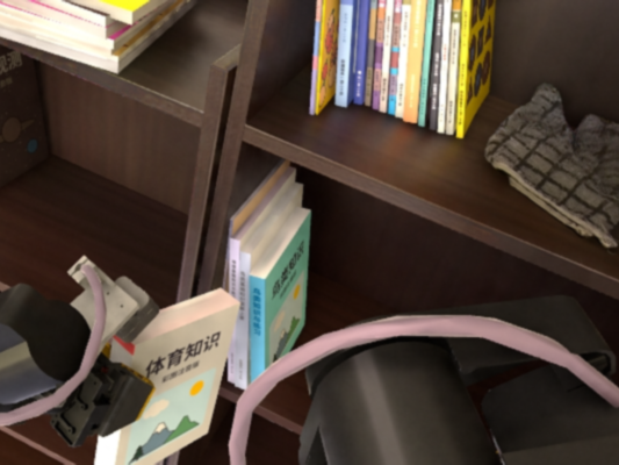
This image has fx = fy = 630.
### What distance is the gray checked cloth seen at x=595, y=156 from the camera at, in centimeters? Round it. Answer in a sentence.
It's 65 centimeters away.

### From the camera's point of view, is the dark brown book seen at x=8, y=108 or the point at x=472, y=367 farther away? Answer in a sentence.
I think the dark brown book seen at x=8, y=108.

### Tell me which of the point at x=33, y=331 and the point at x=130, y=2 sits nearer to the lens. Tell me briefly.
the point at x=33, y=331

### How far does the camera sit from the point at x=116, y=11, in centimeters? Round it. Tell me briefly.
Approximately 56 centimeters.

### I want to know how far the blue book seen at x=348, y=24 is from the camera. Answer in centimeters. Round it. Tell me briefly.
Roughly 61 centimeters from the viewpoint.

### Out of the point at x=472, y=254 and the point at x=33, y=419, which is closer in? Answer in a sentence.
The point at x=472, y=254 is nearer.

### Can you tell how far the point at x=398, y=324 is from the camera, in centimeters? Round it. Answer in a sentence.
It's 23 centimeters away.

